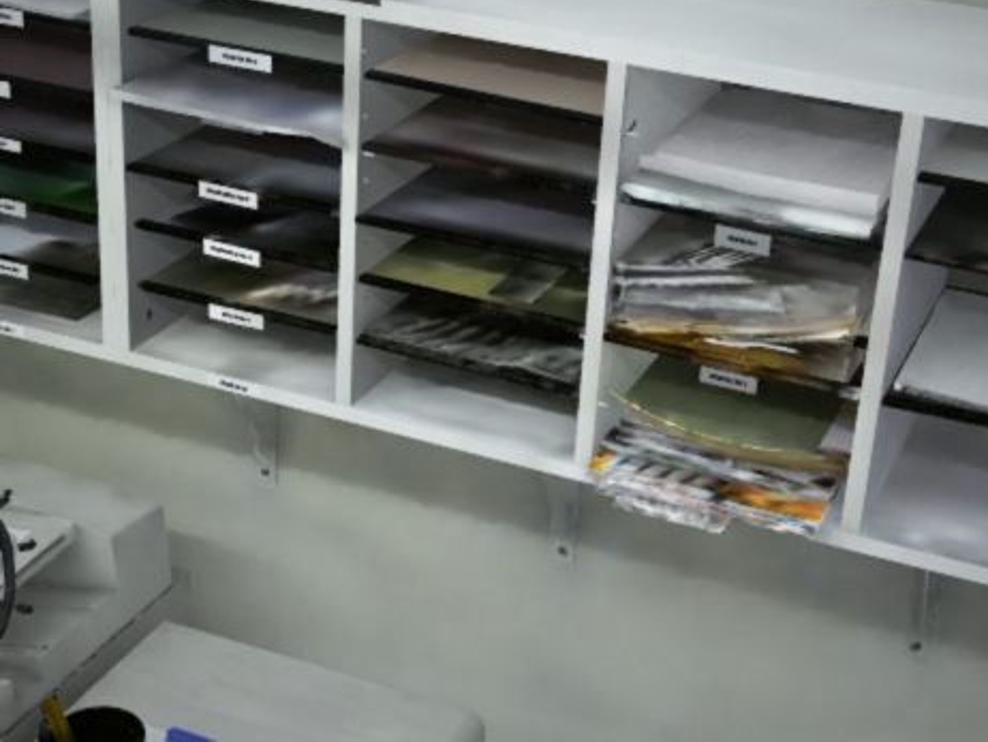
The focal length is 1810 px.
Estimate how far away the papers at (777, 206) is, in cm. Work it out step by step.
Physical size ≈ 22.3 cm
Edges: (620, 186), (883, 220)
Apparent size = √((883 - 620)² + (220 - 186)²) = 265 px
Depth = focal length × physical size / apparent size = 1810 × 22.3 / 265 = 152.3 cm
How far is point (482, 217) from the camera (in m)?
1.67
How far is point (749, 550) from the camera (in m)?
1.99
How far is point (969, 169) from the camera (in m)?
1.47
